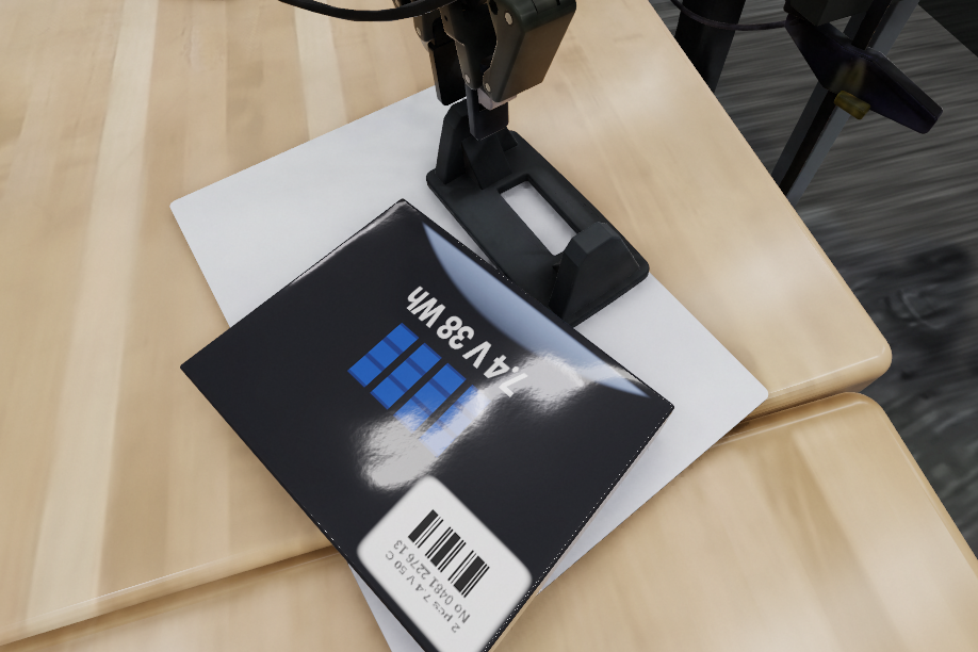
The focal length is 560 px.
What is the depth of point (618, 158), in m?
0.37
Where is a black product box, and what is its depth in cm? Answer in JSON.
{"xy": [476, 468], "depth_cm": 22.2}
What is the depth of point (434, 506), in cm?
21.4
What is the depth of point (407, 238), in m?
0.28
